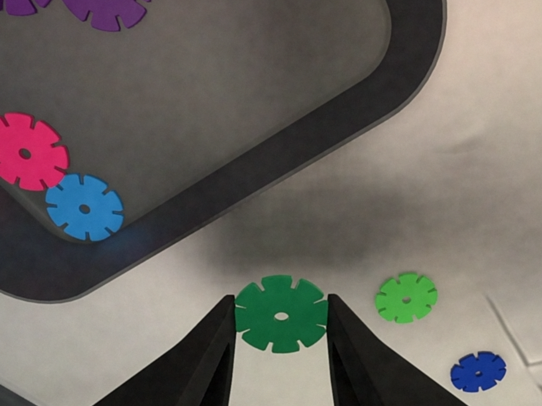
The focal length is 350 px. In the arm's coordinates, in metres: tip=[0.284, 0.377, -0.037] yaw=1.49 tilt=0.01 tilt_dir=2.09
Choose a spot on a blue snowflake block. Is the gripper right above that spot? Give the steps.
Blue snowflake block: pixel (467, 382)
Spot straight below the gripper: (280, 228)
Gap right in the picture ≈ 0.112 m
Gap up in the picture ≈ -0.106 m
Picture right, in the arm's axes = (cos(yaw), sin(yaw)) = (cos(1.49), sin(1.49)) = (0.081, 0.997)
Picture up, in the arm's axes = (-sin(yaw), cos(yaw)) = (-0.997, 0.081)
Move = gap right × picture right + gap up × picture up = 0.112 × (0.081, 0.997) + (-0.106) × (-0.997, 0.081) = (0.115, 0.103) m
Goal = tip + move = (0.284, 0.377) + (0.115, 0.103) = (0.399, 0.480) m
Distance to move = √(0.115² + 0.103²) = 0.154 m
Lined up (within 0.02 m)? 0.154 ≥ 0.02, so no
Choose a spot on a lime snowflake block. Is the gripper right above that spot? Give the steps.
Lime snowflake block: pixel (412, 291)
Spot straight below the gripper: (280, 228)
Gap right in the picture ≈ 0.068 m
Gap up in the picture ≈ -0.037 m
Picture right, in the arm's axes = (cos(yaw), sin(yaw)) = (cos(1.49), sin(1.49)) = (0.081, 0.997)
Picture up, in the arm's axes = (-sin(yaw), cos(yaw)) = (-0.997, 0.081)
Move = gap right × picture right + gap up × picture up = 0.068 × (0.081, 0.997) + (-0.037) × (-0.997, 0.081) = (0.042, 0.065) m
Goal = tip + move = (0.284, 0.377) + (0.042, 0.065) = (0.326, 0.442) m
Distance to move = √(0.042² + 0.065²) = 0.077 m
Lined up (within 0.02 m)? 0.077 ≥ 0.02, so no
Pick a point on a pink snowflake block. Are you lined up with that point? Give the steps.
Pink snowflake block: pixel (19, 129)
Spot straight below the gripper: (280, 228)
Gap right in the picture ≈ -0.104 m
Gap up in the picture ≈ 0.048 m
Picture right, in the arm's axes = (cos(yaw), sin(yaw)) = (cos(1.49), sin(1.49)) = (0.081, 0.997)
Picture up, in the arm's axes = (-sin(yaw), cos(yaw)) = (-0.997, 0.081)
Move = gap right × picture right + gap up × picture up = -0.104 × (0.081, 0.997) + 0.048 × (-0.997, 0.081) = (-0.056, -0.100) m
Goal = tip + move = (0.284, 0.377) + (-0.056, -0.100) = (0.228, 0.277) m
Distance to move = √((-0.056)² + (-0.100)²) = 0.115 m
Lined up (within 0.02 m)? 0.115 ≥ 0.02, so no
